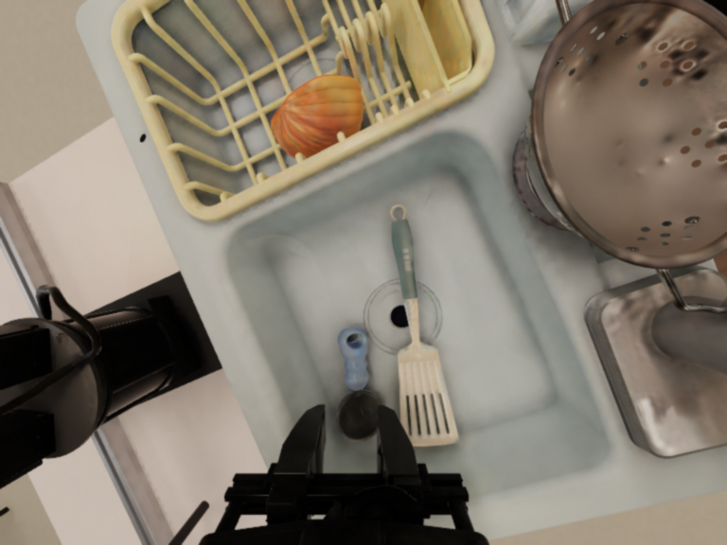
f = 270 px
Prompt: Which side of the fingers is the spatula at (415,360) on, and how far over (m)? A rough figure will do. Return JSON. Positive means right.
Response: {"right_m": 0.05}

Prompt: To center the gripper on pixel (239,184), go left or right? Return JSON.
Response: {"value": "left"}

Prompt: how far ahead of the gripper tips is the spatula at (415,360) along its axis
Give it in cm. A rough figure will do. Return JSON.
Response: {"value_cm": 6}

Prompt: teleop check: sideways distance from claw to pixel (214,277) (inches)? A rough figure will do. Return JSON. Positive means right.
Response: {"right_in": -3}

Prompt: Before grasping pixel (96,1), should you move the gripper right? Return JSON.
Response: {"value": false}

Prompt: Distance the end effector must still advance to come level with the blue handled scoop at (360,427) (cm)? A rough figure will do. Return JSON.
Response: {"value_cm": 5}

